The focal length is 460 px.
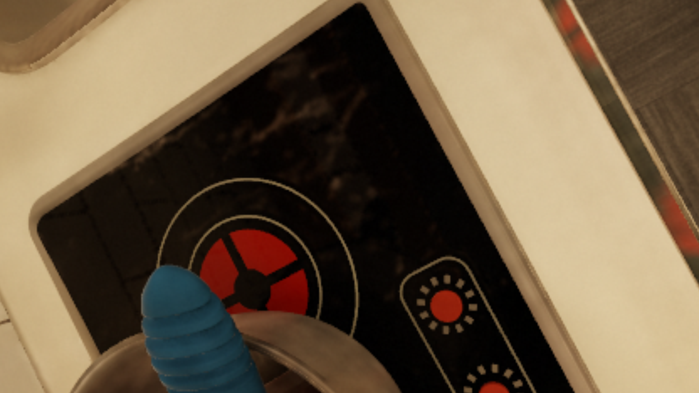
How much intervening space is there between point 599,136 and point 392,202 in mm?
76

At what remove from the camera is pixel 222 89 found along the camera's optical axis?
0.624 feet

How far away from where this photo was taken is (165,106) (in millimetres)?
206

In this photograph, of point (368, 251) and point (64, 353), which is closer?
point (368, 251)

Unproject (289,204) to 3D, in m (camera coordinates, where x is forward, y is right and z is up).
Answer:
(0.185, -0.021, -0.003)

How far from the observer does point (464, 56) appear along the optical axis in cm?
15.9

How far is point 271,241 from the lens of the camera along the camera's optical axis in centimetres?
18.9

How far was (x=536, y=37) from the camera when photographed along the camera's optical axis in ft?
0.490

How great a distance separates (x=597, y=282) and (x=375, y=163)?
8.9cm

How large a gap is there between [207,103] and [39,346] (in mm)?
150

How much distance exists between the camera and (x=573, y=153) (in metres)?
0.149

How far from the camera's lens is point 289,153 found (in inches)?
7.19

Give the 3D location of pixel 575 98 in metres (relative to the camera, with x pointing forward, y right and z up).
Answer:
(0.147, 0.078, 0.034)

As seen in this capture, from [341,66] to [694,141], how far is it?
2.519 feet

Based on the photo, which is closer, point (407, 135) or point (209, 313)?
point (209, 313)

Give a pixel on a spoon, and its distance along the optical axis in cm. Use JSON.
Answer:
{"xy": [194, 351], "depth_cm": 10.9}

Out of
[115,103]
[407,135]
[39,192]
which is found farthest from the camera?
[39,192]

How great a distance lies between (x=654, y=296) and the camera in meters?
0.143
